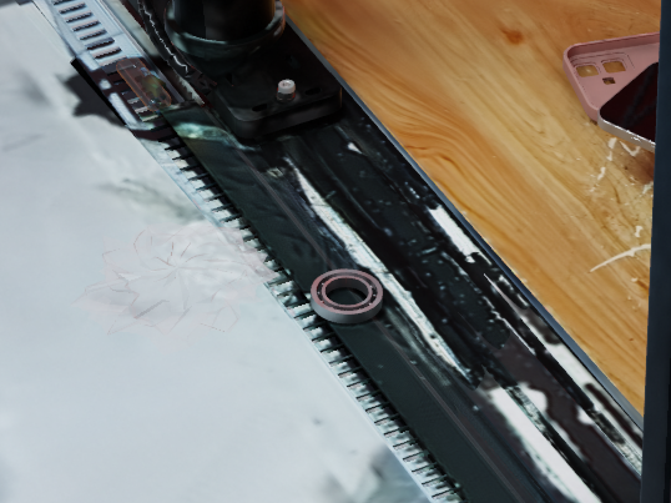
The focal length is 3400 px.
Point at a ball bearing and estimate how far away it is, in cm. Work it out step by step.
Location: (318, 288)
Edges: (310, 295), (382, 295)
Span in pixels = 382 - 310 = 72 px
Actual span ≈ 4.1 cm
Depth = focal length · actual span / span in pixels = 3400 · 4.1 / 72 = 193.6 cm
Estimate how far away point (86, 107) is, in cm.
210.0
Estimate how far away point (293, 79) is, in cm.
208.6
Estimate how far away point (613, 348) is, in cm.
190.7
